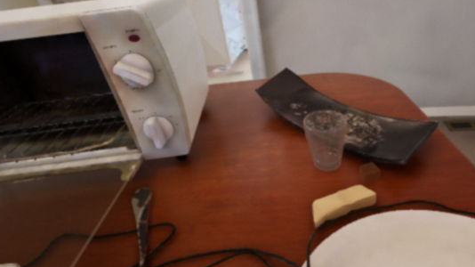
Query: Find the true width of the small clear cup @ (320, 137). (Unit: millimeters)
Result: 42 millimeters.
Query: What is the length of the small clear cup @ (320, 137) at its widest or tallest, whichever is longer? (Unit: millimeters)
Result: 77 millimeters.
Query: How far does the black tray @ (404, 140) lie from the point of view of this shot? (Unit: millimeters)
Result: 345 millimeters.
